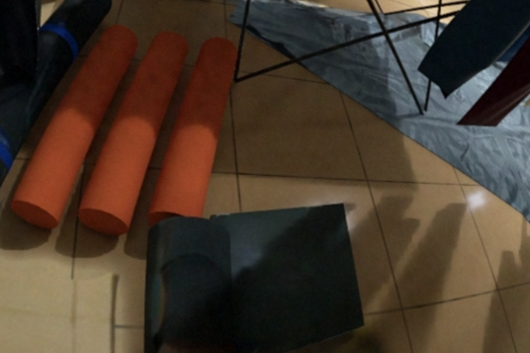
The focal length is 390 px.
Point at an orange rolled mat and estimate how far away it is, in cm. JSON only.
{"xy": [175, 174], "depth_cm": 63.4}
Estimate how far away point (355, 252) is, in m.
0.763
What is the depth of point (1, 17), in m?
0.520
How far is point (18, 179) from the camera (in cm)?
60.9
